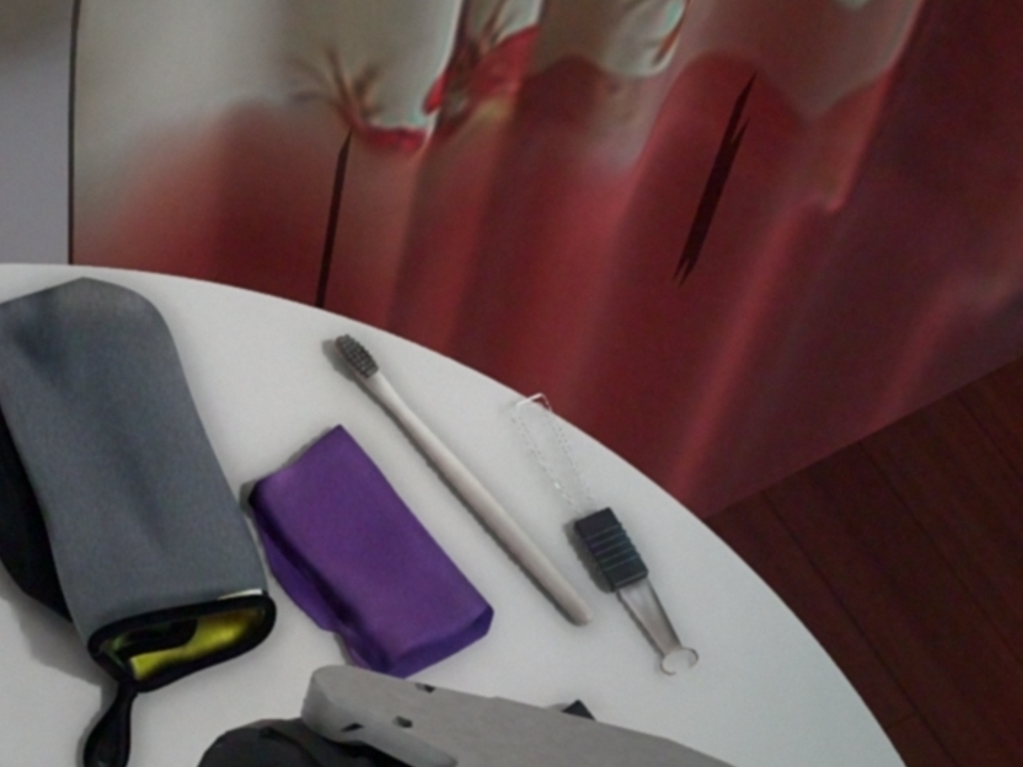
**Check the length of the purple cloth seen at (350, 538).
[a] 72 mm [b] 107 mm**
b

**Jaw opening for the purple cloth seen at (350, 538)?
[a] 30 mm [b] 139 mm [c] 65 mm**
c

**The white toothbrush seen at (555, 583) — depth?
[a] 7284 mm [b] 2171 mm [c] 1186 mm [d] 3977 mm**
c

